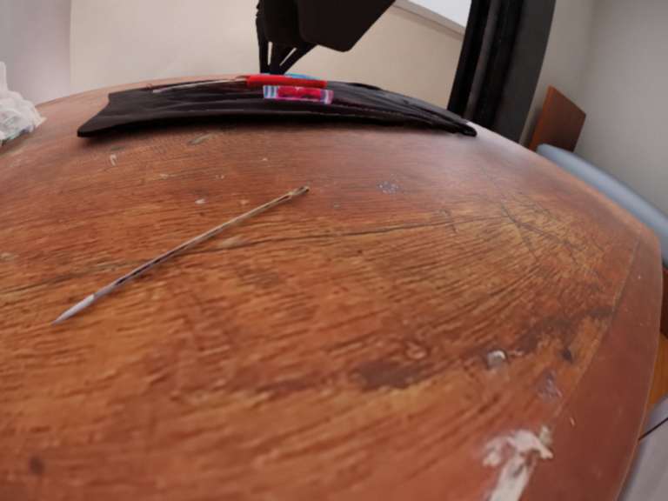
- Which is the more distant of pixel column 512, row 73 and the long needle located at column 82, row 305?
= pixel column 512, row 73
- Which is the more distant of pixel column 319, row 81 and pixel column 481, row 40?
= pixel column 481, row 40
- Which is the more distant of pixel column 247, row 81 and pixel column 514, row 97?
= pixel column 514, row 97
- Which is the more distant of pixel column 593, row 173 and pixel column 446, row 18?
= pixel column 593, row 173
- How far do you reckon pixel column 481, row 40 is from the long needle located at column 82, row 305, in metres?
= 0.525
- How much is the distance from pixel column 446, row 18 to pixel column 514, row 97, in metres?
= 0.836
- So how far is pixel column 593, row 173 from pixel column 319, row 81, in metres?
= 1.781
